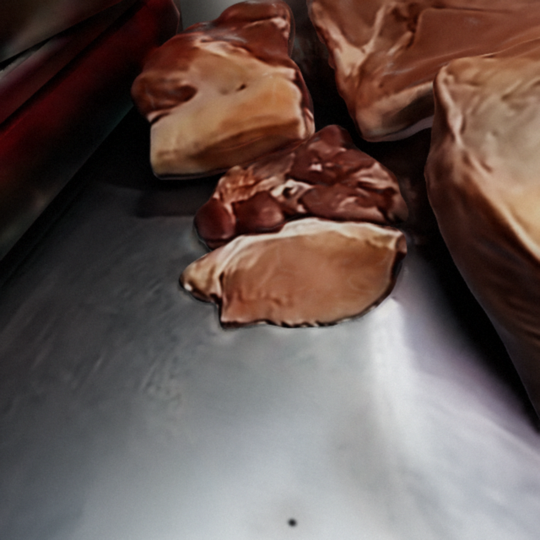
depth of the pork chunk located at (240, 108)
(in millimetres) approx. 310 millimetres
depth of pixel (498, 261)
(in millimetres) approx. 213 millimetres
depth of pixel (20, 527)
(in millimetres) approx. 214 millimetres
